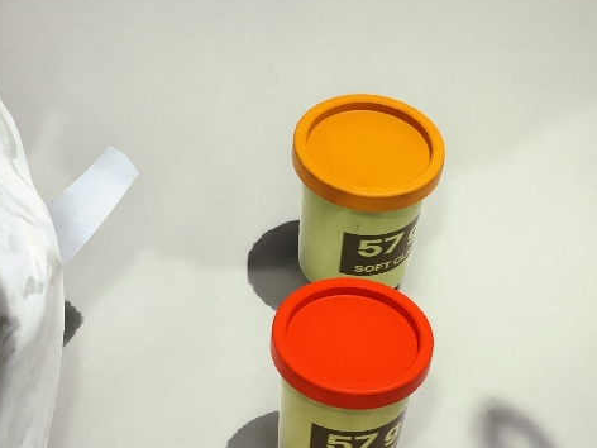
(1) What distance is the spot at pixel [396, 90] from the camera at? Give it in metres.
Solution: The estimated depth of the spot at pixel [396, 90] from the camera is 1.130 meters.
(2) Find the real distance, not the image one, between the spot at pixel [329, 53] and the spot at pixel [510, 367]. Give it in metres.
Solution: The spot at pixel [329, 53] and the spot at pixel [510, 367] are 0.166 meters apart.
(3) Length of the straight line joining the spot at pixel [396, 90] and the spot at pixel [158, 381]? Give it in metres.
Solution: The distance from the spot at pixel [396, 90] to the spot at pixel [158, 381] is 0.174 meters.
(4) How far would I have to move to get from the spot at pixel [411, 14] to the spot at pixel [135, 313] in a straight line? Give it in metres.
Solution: The segment joining the spot at pixel [411, 14] and the spot at pixel [135, 313] has a length of 0.193 meters.
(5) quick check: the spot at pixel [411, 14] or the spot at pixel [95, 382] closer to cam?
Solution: Of the spot at pixel [411, 14] and the spot at pixel [95, 382], the camera is closer to the spot at pixel [95, 382].
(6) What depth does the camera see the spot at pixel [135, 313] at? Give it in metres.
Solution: In this image, the depth of the spot at pixel [135, 313] is roughly 1.035 meters.
